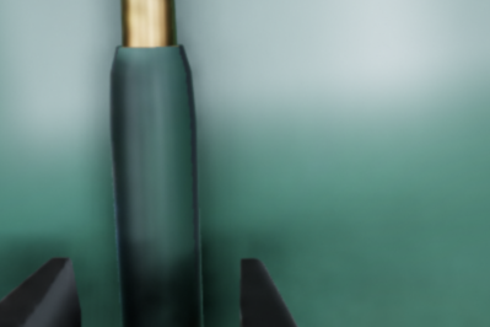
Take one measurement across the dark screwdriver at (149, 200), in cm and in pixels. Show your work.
Physical size ~ 1.3 cm
Endpoints: (114, 201), (198, 199)
Size in pixels = sqrt((198 - 114)**2 + (201 - 199)**2) = 84 px
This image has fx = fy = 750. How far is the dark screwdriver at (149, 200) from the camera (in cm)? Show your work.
Depth = focal length * physical size / size in pixels = 750 * 1.3 / 84 = 11.6 cm
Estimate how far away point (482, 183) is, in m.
0.13
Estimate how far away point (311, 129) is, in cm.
12.8
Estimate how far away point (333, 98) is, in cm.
12.7
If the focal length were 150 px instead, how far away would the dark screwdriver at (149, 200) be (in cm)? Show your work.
Depth = focal length * physical size / size in pixels = 150 * 1.3 / 84 = 2.3 cm
